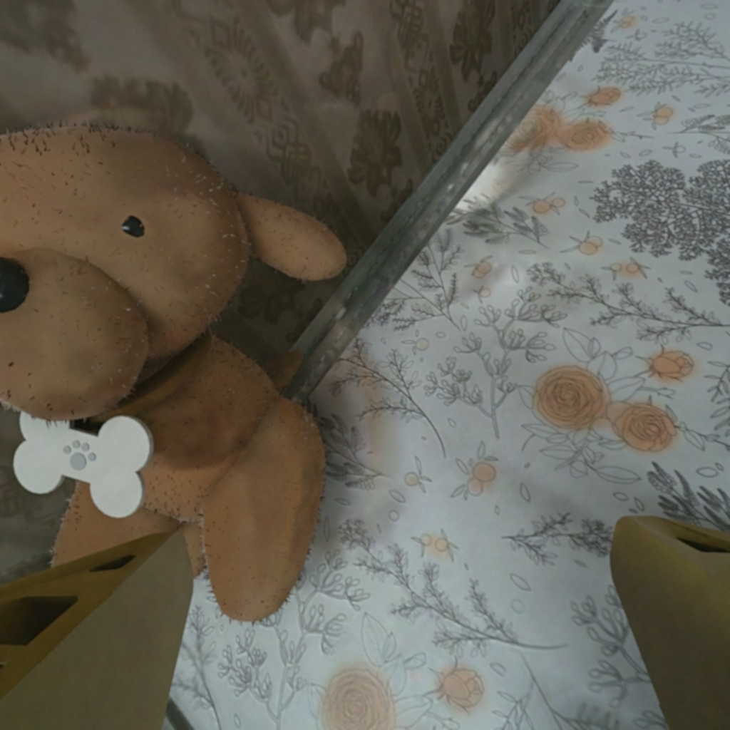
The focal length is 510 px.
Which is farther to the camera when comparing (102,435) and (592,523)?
(592,523)

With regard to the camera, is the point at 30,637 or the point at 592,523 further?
the point at 592,523

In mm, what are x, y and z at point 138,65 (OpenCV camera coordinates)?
(-115, -152, 256)

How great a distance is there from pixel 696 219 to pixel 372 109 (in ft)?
0.783

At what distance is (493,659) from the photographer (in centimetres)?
25.1

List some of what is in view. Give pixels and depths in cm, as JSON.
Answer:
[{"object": "brown plush dog", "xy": [138, 388], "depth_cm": 21.0}]

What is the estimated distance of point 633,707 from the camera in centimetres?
22.6

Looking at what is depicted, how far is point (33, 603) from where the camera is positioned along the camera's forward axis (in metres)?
0.073

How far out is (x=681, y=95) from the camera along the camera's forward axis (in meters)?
0.355

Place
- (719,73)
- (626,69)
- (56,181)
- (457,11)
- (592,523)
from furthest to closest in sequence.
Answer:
(457,11) → (626,69) → (719,73) → (592,523) → (56,181)

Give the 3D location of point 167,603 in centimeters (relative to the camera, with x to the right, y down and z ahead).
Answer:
(-3.4, 4.1, 8.7)

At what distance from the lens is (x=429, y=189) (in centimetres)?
45.5

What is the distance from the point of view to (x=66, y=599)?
0.072 m

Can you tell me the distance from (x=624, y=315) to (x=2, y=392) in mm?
308

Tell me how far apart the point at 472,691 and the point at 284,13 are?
15.21 inches

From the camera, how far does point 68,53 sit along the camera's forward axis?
23.3cm

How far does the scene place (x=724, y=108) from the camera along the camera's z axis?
339 millimetres
